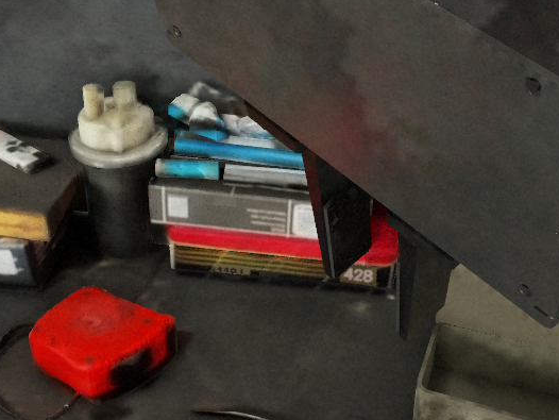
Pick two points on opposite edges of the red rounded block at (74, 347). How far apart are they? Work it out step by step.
Real size ≈ 7.1 cm
Endpoints: (51, 308), (107, 402)
Size in pixels = √((107 - 51)² + (402 - 308)²) = 109 px
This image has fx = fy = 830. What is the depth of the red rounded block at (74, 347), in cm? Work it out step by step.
Depth = focal length × real size / size in pixels = 830 × 7.1 / 109 = 54.1 cm
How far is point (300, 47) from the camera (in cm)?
22.0
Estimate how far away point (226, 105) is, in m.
0.596
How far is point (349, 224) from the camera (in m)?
0.327
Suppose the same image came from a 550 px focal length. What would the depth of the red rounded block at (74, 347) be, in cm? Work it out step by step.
Depth = focal length × real size / size in pixels = 550 × 7.1 / 109 = 35.8 cm
